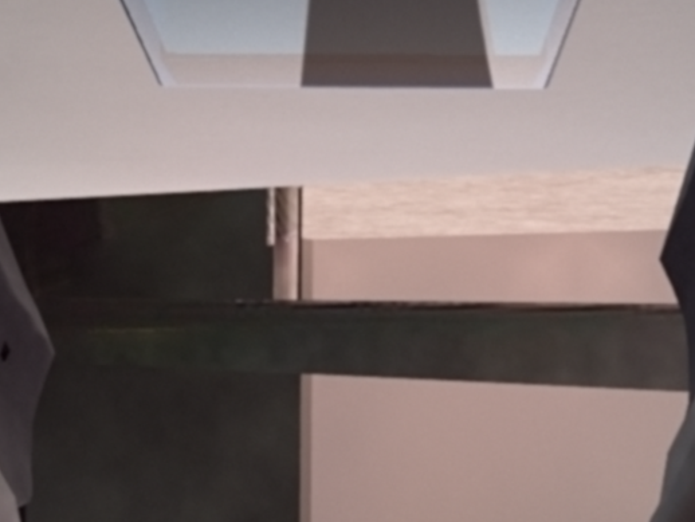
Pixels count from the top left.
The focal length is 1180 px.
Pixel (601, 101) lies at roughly 27.4 cm from the camera.
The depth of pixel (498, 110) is 28.8 cm.
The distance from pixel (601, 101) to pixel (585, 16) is 7.7 cm.
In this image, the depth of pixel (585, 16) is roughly 19.9 cm.
